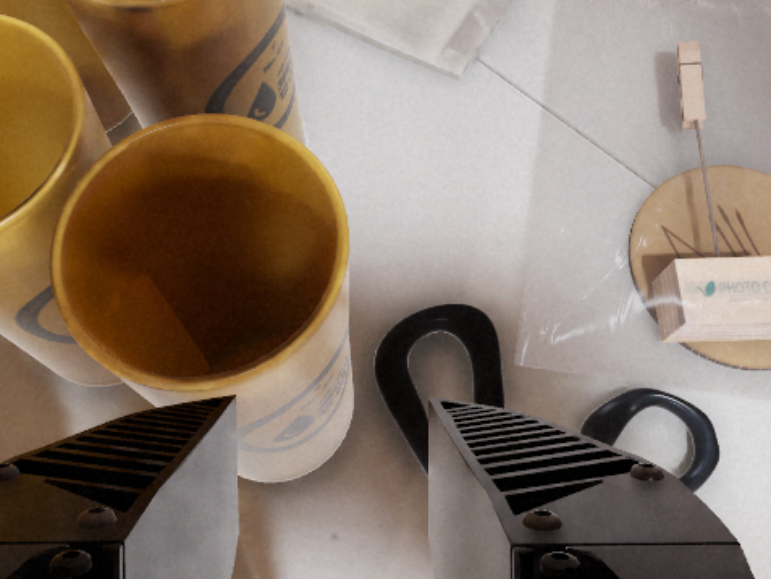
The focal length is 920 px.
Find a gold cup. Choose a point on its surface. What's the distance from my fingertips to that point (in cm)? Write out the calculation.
Where the fingertips would meet: at (333, 478), depth ≈ 15.0 cm
Gold cup: at (240, 287), depth ≈ 29.6 cm
Forward = object depth − fingertip depth = 29.6 − 15.0 = 14.6 cm
Right of the fingertips ≈ -3.3 cm
Down from the fingertips ≈ -1.6 cm
Total distance = √(forward² + right² + down²) = √(14.6² + (-3.3)² + (-1.6)²) = 15.1 cm
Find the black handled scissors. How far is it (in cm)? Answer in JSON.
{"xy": [406, 403], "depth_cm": 31.2}
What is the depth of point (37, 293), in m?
0.240
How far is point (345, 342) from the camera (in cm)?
24.2
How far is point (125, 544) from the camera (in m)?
0.089
